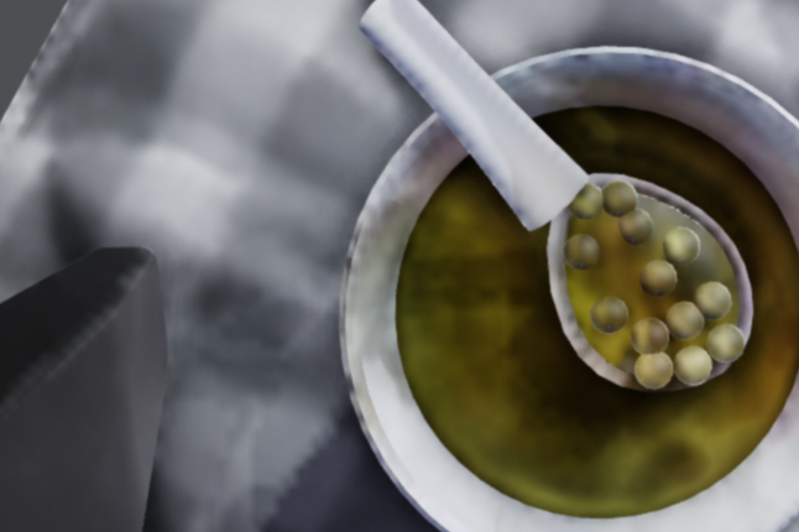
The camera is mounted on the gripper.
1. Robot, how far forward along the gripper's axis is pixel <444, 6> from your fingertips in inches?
Around 1 inch
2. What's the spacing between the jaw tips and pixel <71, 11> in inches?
Around 2 inches
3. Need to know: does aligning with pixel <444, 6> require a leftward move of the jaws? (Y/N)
Y
